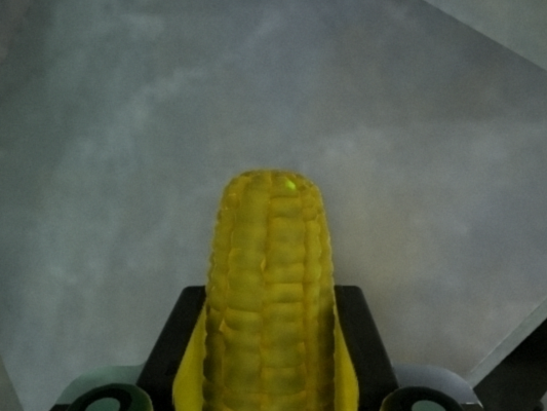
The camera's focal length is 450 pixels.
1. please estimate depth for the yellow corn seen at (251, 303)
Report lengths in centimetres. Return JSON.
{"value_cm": 8.7}
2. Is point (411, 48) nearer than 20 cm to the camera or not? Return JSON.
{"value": true}
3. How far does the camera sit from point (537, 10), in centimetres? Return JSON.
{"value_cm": 8.6}
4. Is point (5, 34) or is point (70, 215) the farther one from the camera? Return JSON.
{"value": "point (5, 34)"}
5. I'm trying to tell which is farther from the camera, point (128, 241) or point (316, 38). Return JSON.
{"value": "point (128, 241)"}
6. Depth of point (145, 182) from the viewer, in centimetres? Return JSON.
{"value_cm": 18.8}
